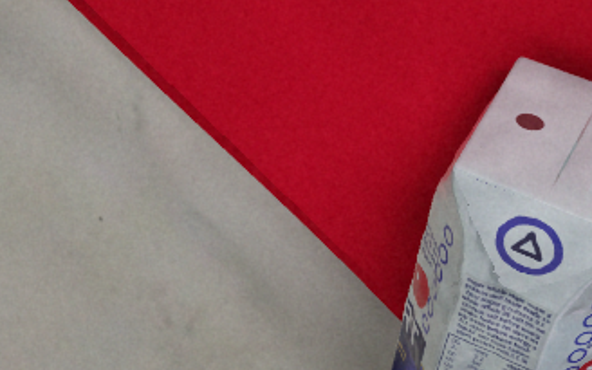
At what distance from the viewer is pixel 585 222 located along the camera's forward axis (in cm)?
25.8

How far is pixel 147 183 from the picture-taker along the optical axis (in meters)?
0.396

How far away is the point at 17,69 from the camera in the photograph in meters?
0.395

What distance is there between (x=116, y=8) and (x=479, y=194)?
0.132m

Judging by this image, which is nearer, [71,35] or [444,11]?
[444,11]

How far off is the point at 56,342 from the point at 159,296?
62mm

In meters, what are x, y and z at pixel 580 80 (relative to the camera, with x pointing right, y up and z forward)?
(0.062, 0.023, 0.290)

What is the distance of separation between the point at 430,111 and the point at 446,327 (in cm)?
5.9

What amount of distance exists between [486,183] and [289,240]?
0.407 ft

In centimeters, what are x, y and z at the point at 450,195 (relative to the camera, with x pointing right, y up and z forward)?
(3.2, -0.2, 27.4)

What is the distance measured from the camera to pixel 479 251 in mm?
275

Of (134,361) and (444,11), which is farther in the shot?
(134,361)

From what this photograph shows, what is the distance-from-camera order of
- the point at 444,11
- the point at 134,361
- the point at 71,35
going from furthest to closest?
the point at 134,361
the point at 71,35
the point at 444,11

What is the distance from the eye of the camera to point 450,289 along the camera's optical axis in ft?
0.947

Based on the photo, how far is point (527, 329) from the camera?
0.921 ft

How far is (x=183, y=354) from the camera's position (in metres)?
0.436

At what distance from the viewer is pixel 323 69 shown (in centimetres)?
33.3

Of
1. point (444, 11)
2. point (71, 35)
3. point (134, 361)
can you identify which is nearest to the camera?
point (444, 11)

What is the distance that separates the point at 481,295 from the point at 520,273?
0.014m

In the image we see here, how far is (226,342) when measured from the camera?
1.381 ft

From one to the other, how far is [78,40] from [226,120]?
2.04 inches

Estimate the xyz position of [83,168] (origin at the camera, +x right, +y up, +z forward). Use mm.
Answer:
(-65, 5, 406)
